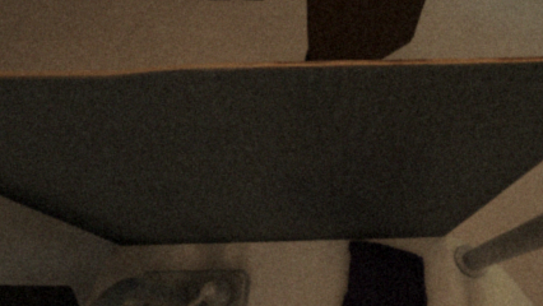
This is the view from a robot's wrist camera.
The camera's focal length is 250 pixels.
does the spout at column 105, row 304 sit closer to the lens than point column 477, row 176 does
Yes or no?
no
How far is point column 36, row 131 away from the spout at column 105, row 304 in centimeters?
13.6
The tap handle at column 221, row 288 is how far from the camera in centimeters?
33.1
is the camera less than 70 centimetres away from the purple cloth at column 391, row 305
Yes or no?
yes
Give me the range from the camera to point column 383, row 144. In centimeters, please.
17.2
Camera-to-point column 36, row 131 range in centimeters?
20.0
